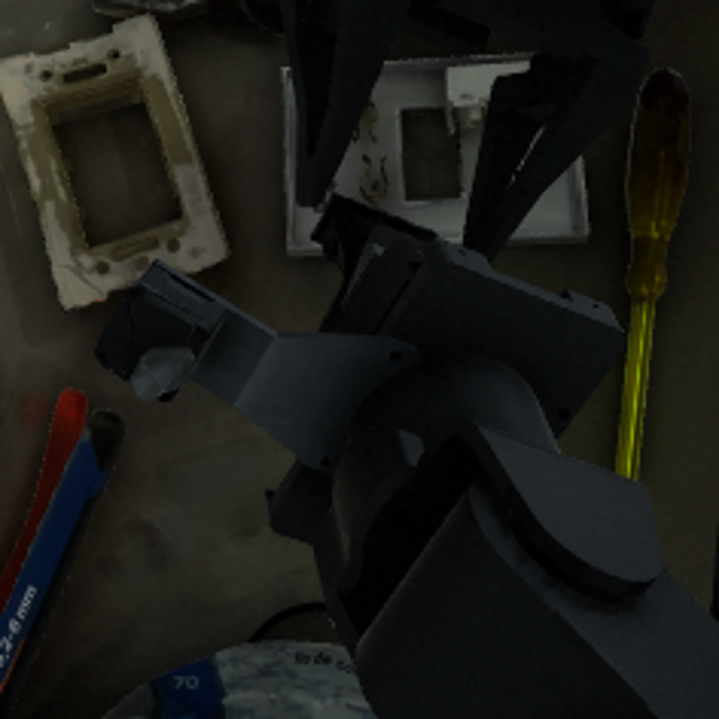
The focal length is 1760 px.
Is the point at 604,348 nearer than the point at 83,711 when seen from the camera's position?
Yes

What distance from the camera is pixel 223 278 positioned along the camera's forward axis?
0.73 m

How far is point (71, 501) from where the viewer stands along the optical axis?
644 mm

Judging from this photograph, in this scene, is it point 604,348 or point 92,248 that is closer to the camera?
point 604,348

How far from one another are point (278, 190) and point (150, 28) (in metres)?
0.09

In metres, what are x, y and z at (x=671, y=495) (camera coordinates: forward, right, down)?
(0.704, 0.121, 0.053)

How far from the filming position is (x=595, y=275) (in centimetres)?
73.2

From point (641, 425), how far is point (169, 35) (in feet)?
0.86

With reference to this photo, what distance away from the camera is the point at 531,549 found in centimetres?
42.1

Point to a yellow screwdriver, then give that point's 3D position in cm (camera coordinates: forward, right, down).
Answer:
(668, 147), at (72.3, 12.4, -8.6)

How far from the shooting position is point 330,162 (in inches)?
22.11

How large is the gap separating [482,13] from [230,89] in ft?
0.71

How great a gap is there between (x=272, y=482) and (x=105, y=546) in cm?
7.1

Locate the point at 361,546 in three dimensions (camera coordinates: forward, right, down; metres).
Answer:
(0.465, 0.000, 0.049)

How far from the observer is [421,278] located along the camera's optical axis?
1.578 feet

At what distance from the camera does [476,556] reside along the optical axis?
418 mm

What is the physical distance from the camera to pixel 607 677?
399 mm
